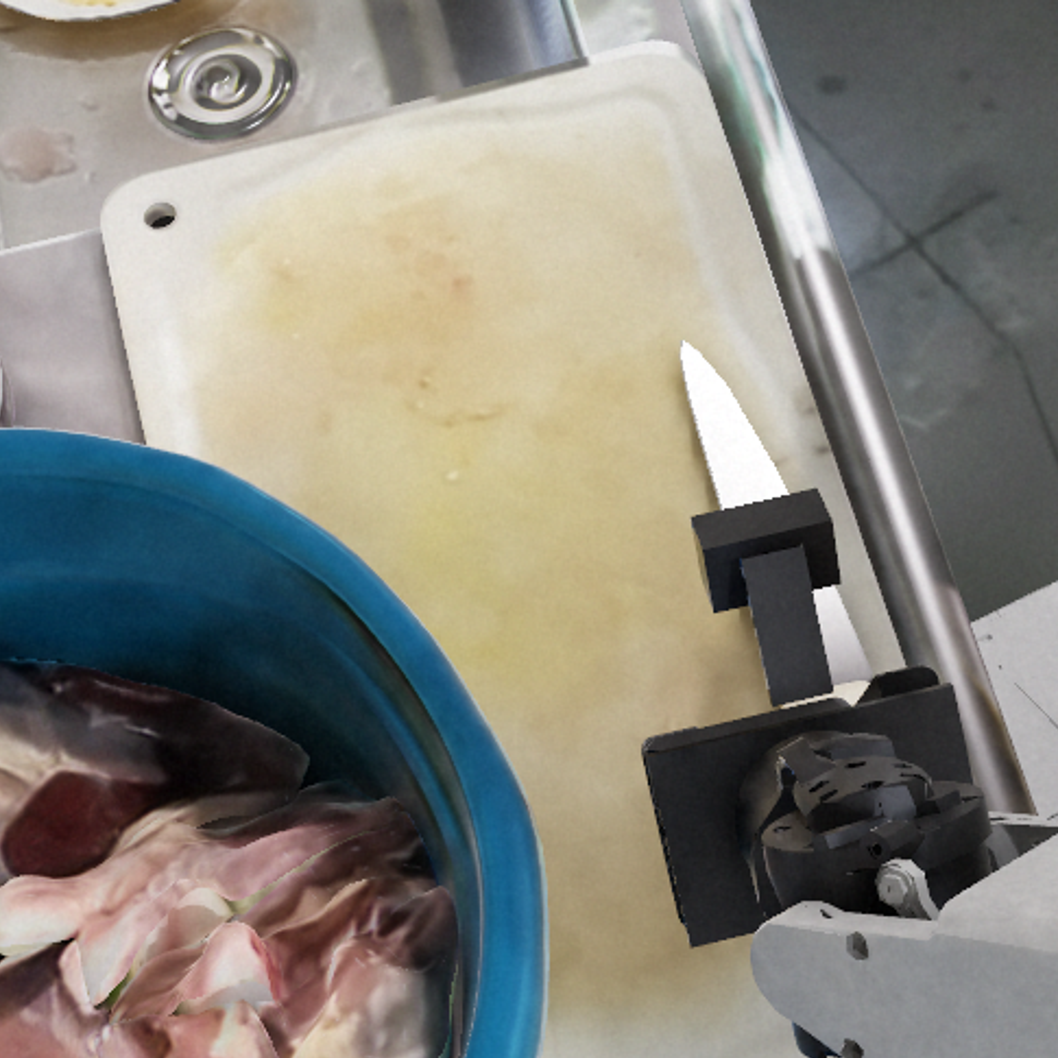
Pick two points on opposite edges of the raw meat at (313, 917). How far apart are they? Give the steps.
Physical size ≈ 10.9 cm
Opposite edges: (158, 1014), (427, 848)
Apparent size = √((427 − 158)² + (1014 − 848)²) = 316 px
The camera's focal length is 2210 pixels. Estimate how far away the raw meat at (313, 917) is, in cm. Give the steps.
Distance = focal length × physical size / apparent size = 2210 × 10.9 / 316 = 76.2 cm
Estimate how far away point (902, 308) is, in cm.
202.1
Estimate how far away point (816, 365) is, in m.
0.97
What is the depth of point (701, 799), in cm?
71.6
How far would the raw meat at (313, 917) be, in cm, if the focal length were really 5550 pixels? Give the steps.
Distance = focal length × physical size / apparent size = 5550 × 10.9 / 316 = 191.4 cm
